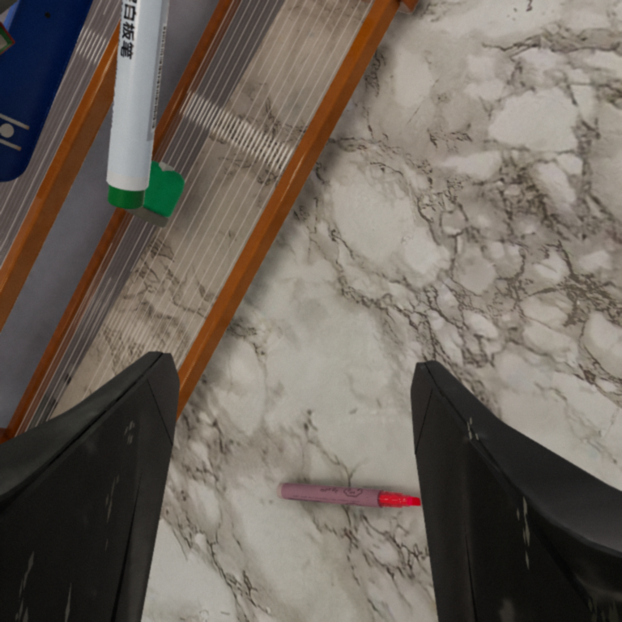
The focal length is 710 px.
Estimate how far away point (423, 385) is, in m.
0.131
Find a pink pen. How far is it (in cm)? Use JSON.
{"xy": [394, 498], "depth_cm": 41.1}
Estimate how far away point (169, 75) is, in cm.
62.4
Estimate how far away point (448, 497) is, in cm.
11.1
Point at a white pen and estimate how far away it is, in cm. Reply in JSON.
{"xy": [127, 175], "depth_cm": 17.2}
